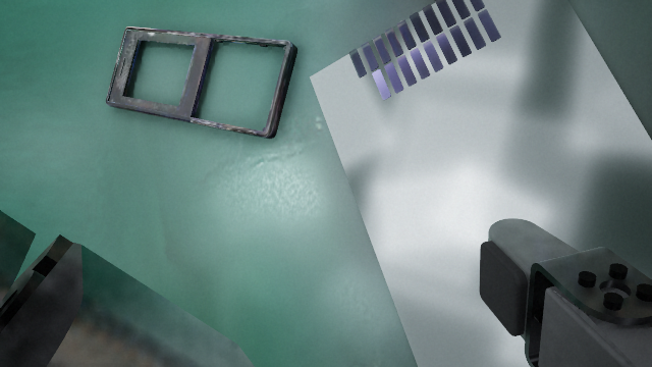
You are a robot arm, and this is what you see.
the spot at x=14, y=187 distance from viewpoint: 34.4 cm
nearest to cam (the spot at x=71, y=59|the spot at x=42, y=331): the spot at x=42, y=331
estimated depth of the spot at x=332, y=205: 23.4 cm
the spot at x=42, y=331 to the spot at x=289, y=284 dist: 20.4 cm
camera-to-spot at x=444, y=49 distance: 21.8 cm
